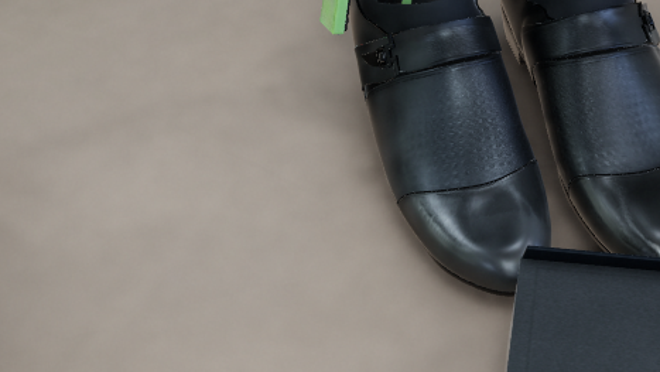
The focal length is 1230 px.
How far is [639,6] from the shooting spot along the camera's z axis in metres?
0.74

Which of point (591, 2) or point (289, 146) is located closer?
point (591, 2)

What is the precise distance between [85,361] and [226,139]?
0.609 feet

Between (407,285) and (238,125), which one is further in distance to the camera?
(238,125)

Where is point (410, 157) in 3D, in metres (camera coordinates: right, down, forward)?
(0.048, -0.017, 0.736)

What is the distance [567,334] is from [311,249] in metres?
0.20

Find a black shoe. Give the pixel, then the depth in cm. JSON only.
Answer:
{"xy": [599, 112], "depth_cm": 71.8}

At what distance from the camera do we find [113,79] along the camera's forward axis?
0.86 m

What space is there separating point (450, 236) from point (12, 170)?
29.9 centimetres

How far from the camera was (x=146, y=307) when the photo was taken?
72.4 cm

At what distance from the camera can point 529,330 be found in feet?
1.97

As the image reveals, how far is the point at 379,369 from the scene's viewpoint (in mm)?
682

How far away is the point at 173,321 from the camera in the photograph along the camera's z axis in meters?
0.72

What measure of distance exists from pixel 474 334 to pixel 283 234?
0.450ft

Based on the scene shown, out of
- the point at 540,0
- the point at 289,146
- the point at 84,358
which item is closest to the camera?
the point at 84,358

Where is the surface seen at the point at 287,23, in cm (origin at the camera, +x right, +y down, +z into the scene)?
(-3.0, -11.7, 88.7)

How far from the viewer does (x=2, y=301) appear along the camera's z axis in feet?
2.42

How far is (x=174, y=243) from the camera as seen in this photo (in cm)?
75.6
